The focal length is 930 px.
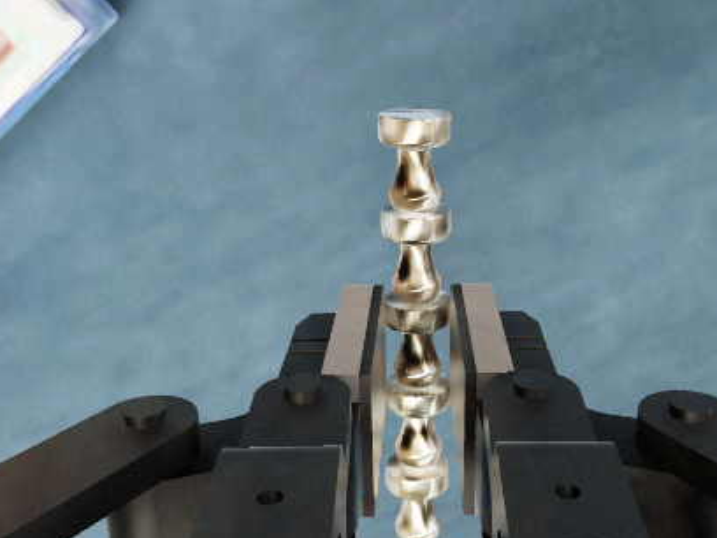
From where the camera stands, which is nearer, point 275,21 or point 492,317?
point 492,317

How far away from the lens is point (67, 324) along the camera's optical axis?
9.77 inches

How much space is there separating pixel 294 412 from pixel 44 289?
0.498 feet

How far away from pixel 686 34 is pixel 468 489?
137 mm

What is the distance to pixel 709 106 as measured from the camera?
0.220 metres

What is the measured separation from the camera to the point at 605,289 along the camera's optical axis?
0.238 meters

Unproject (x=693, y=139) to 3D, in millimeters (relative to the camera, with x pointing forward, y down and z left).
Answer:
(223, -32, -82)

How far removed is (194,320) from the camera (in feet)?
0.808

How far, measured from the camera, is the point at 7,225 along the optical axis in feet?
0.787

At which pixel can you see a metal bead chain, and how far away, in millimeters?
(417, 271), 153 millimeters

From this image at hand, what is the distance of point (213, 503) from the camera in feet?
0.282

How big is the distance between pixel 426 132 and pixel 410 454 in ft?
0.190

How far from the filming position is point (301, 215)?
0.771 ft

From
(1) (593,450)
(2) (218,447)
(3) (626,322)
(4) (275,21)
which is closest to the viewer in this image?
(1) (593,450)

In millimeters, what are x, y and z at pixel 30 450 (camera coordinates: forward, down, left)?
(106, 20, 36)

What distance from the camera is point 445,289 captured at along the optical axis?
24.0cm

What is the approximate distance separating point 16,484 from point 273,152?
0.461 feet

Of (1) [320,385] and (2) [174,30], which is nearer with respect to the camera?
(1) [320,385]
